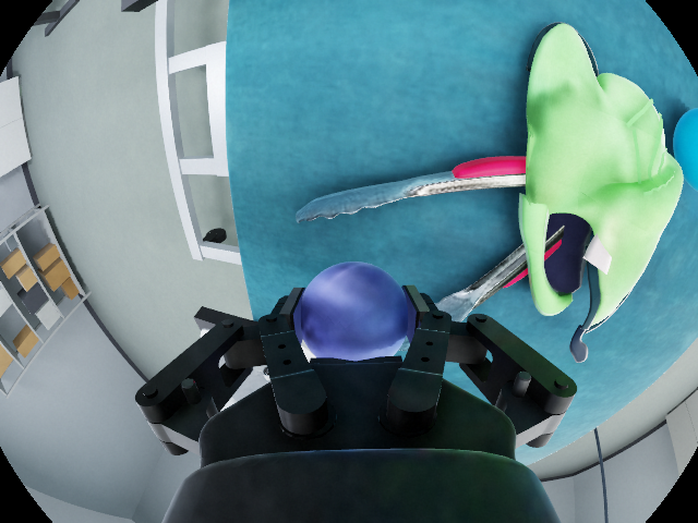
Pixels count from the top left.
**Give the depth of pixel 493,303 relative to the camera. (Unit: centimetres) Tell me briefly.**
About 20.8 centimetres.

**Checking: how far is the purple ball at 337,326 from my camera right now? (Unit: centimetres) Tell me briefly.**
Roughly 11.9 centimetres.

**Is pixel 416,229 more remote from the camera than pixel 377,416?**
yes

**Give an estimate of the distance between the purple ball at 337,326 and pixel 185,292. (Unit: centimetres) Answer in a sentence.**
I'd say 181.7 centimetres.

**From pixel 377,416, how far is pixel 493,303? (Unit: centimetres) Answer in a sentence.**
I'd say 18.8 centimetres.

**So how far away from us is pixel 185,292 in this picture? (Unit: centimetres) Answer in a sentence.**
I'd estimate 157.4 centimetres.

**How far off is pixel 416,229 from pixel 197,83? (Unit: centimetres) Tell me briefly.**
Around 109.3 centimetres.

